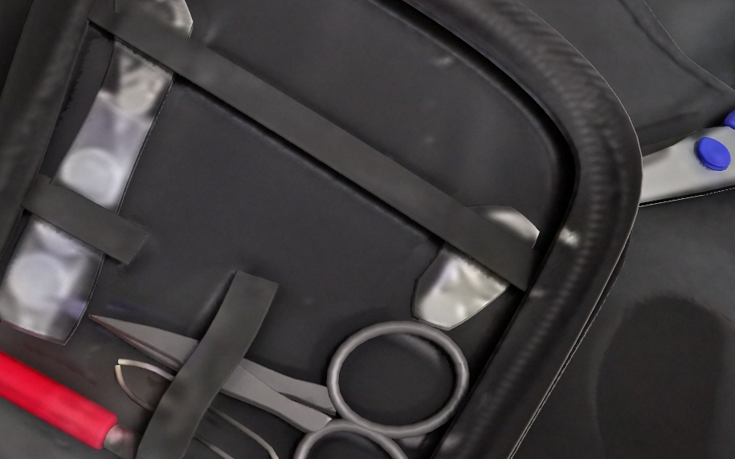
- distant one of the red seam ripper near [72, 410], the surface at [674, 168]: The surface at [674, 168]
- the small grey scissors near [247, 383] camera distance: 23.3 centimeters
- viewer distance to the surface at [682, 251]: 33.4 centimeters
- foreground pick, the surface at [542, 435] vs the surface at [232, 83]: The surface at [232, 83]
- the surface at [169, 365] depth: 23.9 centimeters
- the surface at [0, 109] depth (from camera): 24.6 centimeters
